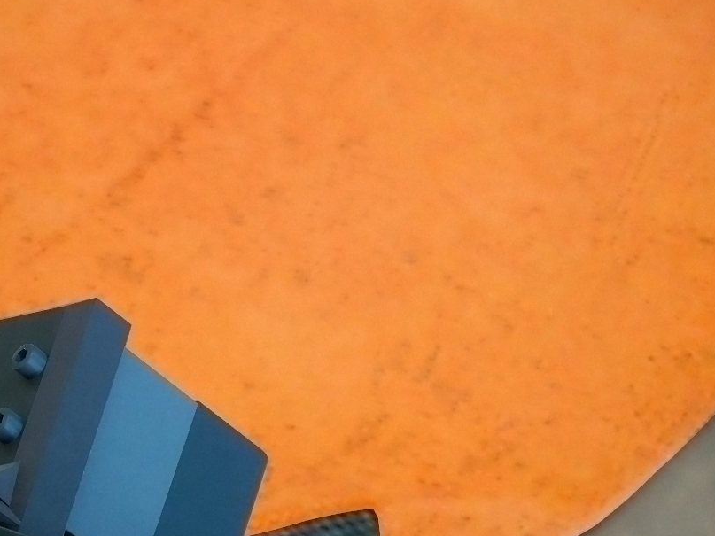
Query: what's the real distance the spot at (470, 446) to the spot at (546, 23)
I need it in centimetres.
Result: 13.2 cm
Query: Determine whether the spot at (470, 446) is located at a distance greater than 200 cm from the camera. True or false?
Result: false
Query: please estimate depth for the spot at (53, 151)
I need it in centimetres.
Result: 93.2 cm
Query: Estimate the distance that separates the spot at (433, 273) and the spot at (708, 532). I need it in centimetres.
Result: 10.3 cm
Query: Between the spot at (524, 359) and the spot at (271, 159), what's the distance? I need it in centimetres.
Result: 9.2 cm
Query: Is the spot at (524, 359) at less than 70 cm from the camera? True or false?
Result: false
